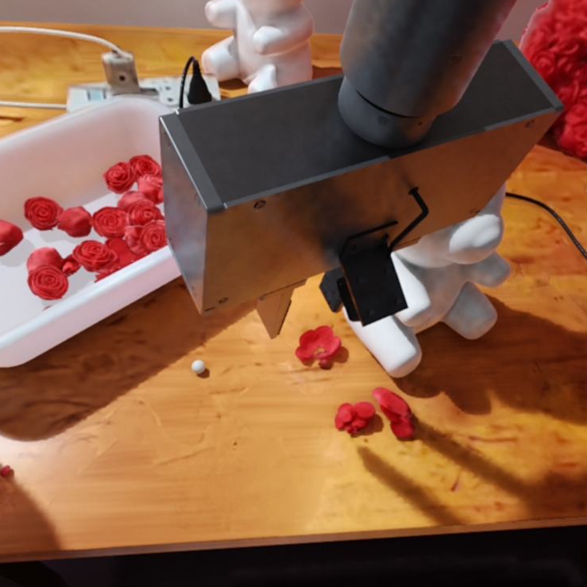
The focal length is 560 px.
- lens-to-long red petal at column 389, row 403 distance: 46 cm
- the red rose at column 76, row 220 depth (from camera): 54 cm
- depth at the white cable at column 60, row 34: 60 cm
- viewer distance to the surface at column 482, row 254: 38 cm
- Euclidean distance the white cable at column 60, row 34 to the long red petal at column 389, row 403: 51 cm
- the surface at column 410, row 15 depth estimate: 16 cm
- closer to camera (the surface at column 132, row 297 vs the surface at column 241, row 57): the surface at column 132, row 297
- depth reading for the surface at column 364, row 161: 20 cm
